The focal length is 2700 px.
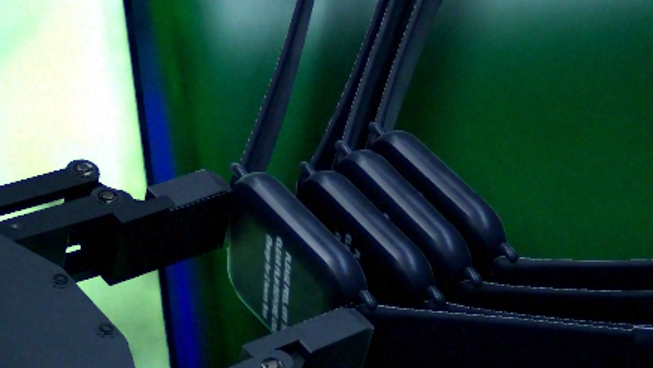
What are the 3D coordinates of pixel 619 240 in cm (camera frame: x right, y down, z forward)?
(6.8, 1.3, 62.7)

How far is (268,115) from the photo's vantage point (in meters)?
0.608

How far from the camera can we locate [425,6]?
648 millimetres

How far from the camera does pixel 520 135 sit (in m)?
0.651

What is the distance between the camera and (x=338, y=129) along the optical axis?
2.025ft

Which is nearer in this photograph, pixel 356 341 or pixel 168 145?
pixel 356 341

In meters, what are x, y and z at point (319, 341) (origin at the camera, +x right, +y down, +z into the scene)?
(-0.002, 0.032, 0.552)

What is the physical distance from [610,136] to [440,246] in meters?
0.089

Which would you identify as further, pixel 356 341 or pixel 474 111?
pixel 474 111

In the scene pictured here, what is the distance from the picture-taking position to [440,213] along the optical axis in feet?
1.927

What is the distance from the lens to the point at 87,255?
0.584 metres

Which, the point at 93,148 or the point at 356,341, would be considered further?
the point at 93,148

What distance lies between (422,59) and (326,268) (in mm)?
119

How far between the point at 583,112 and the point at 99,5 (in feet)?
0.409

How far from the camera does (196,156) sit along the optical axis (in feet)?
2.126

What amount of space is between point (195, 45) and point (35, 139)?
0.052 metres

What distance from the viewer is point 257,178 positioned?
0.579m
